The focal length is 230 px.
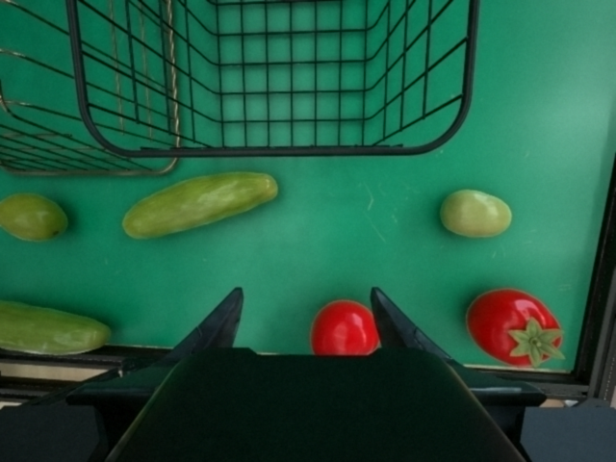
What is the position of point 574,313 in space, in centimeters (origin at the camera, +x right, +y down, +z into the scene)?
(29.9, 9.2, 26.0)

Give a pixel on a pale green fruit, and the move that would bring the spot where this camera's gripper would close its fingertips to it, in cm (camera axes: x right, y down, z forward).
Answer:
[473, 220], offset (15.2, -4.9, 6.5)

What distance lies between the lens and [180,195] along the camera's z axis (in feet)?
0.705

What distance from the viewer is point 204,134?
0.254 meters

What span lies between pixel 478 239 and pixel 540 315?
8.4 centimetres

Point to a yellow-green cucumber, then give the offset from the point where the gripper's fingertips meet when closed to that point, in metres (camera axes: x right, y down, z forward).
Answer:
(206,206), offset (-0.094, -0.063, 0.070)

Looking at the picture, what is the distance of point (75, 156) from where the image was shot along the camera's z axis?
0.866 feet

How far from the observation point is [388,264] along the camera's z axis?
263 millimetres

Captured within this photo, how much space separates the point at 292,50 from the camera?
0.236 meters

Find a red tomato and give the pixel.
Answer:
(504, 315)

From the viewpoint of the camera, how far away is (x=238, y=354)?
0.034 metres

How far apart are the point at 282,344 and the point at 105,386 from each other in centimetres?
22.9

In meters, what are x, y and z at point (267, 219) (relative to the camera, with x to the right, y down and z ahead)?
(-0.046, -0.013, 0.263)

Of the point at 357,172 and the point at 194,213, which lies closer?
the point at 194,213

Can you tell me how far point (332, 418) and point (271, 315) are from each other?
0.885 ft

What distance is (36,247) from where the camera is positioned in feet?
0.922

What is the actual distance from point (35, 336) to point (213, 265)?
0.634 ft

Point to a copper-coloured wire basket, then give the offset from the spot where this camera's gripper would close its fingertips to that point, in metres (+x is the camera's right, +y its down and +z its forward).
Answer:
(145, 172), offset (-0.180, -0.104, 0.111)

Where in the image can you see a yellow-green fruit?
(30, 222)

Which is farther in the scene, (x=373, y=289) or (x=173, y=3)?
(x=173, y=3)

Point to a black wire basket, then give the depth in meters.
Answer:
(210, 153), 0.134 meters

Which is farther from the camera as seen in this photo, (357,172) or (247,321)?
(247,321)

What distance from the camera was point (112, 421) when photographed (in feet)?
0.251
